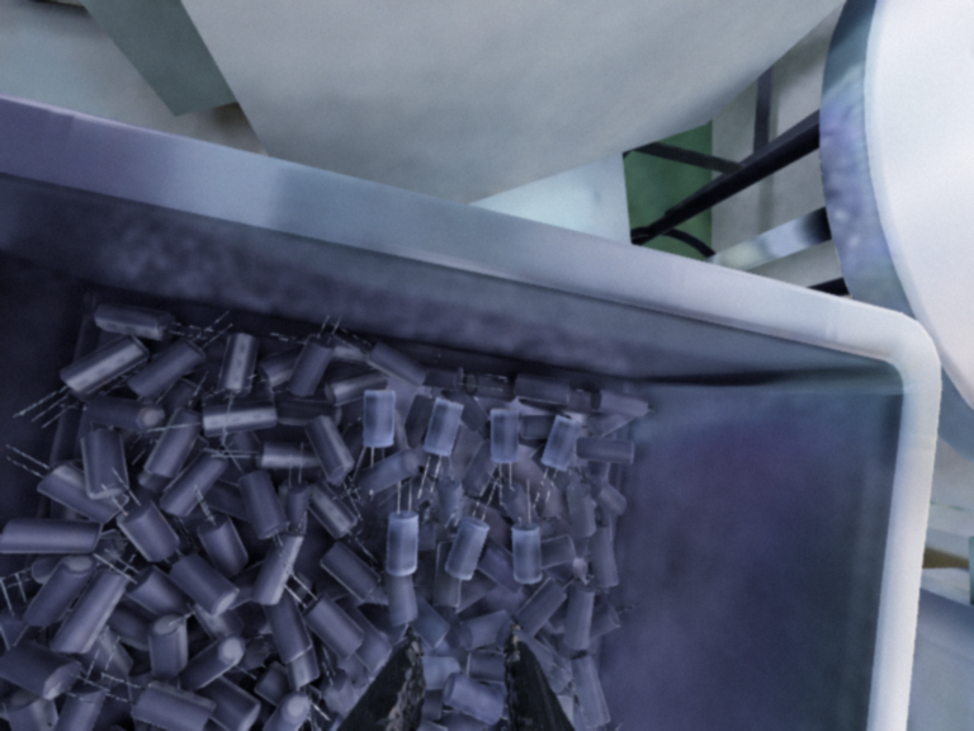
**Along the approach axis only, how far from the fingertips to the capacitor at (320, 609)? In centimeters, please. Number only.**
6.3

**How distant is the surface at (718, 687) from the gripper fingertips? In centimeters, please. Number only.**
11.2

**What left-right and up-down translation of the end effector aligns it with the surface at (572, 119), leaving depth alone? In centimeters, please.**
4.5 right / 16.7 up

